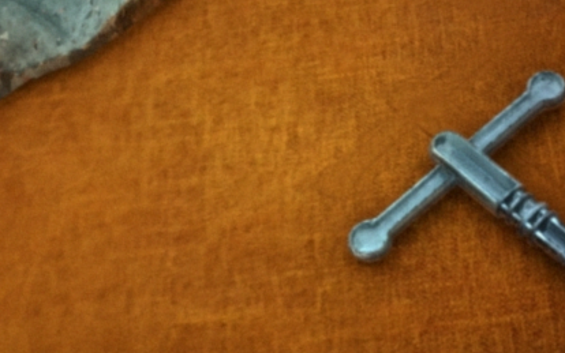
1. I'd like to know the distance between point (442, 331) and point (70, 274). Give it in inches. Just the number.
6.0
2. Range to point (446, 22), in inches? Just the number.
20.3
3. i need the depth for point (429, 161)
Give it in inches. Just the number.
18.7
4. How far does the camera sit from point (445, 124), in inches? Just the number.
19.1
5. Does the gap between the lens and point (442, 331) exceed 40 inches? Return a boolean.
false
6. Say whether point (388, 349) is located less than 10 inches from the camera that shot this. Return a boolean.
false
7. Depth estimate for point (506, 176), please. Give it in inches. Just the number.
17.6
